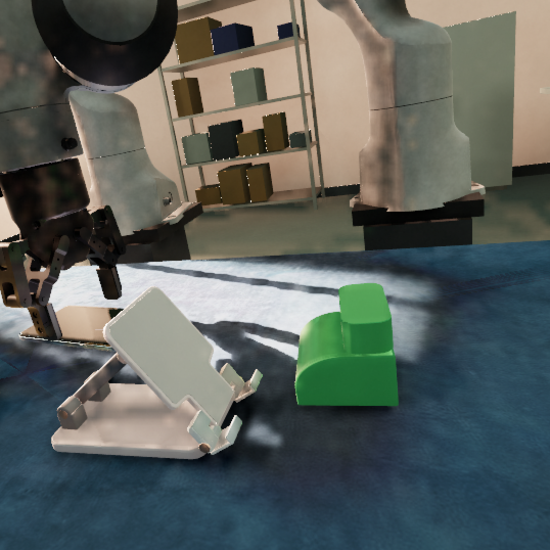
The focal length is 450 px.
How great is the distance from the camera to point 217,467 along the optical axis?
0.259 meters

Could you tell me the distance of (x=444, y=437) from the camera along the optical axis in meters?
0.266

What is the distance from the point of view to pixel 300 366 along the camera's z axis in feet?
0.996

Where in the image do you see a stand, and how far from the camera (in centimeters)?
(184,428), 28.1 centimeters

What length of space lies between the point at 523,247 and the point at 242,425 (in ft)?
1.244

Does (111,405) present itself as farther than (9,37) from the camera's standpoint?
No

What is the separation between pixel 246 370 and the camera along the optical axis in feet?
1.154

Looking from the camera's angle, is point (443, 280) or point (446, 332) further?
point (443, 280)

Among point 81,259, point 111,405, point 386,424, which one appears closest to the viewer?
point 386,424

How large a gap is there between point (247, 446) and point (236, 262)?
0.355 metres

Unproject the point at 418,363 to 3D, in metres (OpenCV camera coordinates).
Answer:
(0.097, 0.062, 0.335)

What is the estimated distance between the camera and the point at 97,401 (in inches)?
12.60

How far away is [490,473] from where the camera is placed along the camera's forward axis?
23.9 centimetres

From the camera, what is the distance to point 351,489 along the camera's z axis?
0.778 ft

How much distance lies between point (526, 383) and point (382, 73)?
1.521 ft

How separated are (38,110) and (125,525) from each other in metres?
0.322

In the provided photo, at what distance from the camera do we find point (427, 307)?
0.415 metres

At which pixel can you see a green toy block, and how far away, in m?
(362,376), 0.289 m

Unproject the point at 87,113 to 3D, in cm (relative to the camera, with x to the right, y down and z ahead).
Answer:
(-32.1, -27.1, 72.9)
